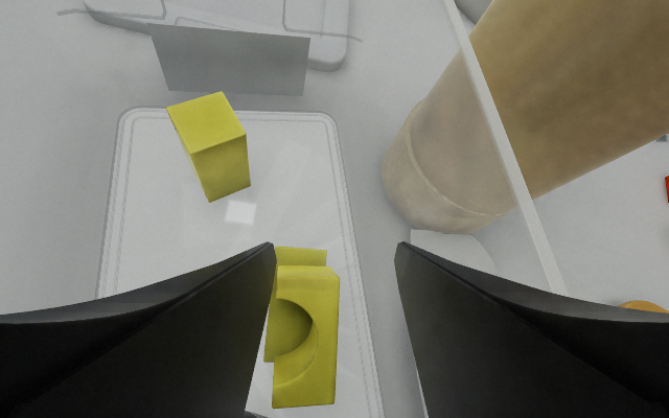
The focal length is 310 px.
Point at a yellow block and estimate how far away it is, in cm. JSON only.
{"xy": [225, 154], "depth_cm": 15.8}
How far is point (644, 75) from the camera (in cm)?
9.2
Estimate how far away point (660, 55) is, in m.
0.086
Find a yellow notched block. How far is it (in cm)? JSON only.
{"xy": [319, 294], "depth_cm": 14.3}
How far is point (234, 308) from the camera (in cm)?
7.4
